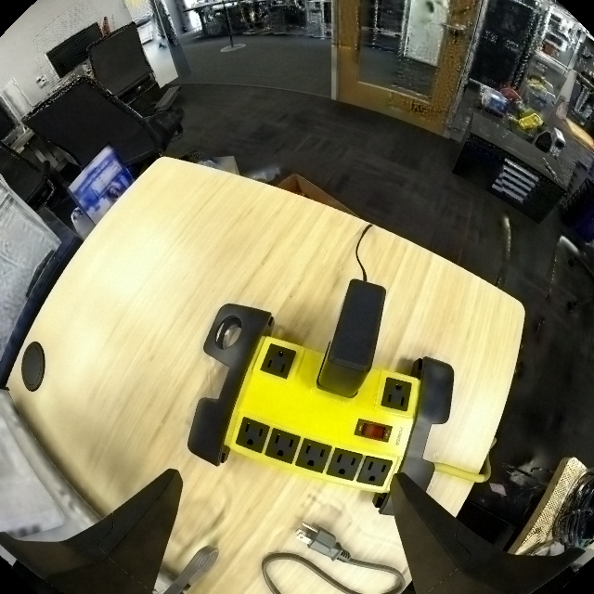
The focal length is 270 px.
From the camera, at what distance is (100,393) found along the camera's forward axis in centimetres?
27.7

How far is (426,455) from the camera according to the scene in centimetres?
23.4

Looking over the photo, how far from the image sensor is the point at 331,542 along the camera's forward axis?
19.1 cm

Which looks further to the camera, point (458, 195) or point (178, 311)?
point (458, 195)

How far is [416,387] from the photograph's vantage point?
0.750ft

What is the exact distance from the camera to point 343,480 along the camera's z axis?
0.201m

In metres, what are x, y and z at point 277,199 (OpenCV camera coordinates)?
(-0.028, -0.139, 0.370)

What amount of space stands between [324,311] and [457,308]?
0.166 m

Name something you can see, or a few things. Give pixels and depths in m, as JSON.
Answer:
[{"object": "grey power cord", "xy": [191, 570], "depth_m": 0.142}, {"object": "black power adapter", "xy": [367, 309], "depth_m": 0.192}, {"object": "yellow power strip", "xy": [328, 440], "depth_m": 0.212}, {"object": "yellow power cord", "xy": [445, 469], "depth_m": 0.205}]

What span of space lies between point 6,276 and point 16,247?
0.232ft

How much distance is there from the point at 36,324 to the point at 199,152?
1.667 meters

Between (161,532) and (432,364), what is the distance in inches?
9.98

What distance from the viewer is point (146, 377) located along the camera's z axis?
0.284 m

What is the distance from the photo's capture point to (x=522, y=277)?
1175 mm

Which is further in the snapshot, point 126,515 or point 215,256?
point 215,256

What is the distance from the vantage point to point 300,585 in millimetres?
181

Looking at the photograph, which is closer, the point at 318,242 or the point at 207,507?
the point at 207,507

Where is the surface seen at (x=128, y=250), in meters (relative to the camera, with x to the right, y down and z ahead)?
(-0.258, -0.072, 0.357)
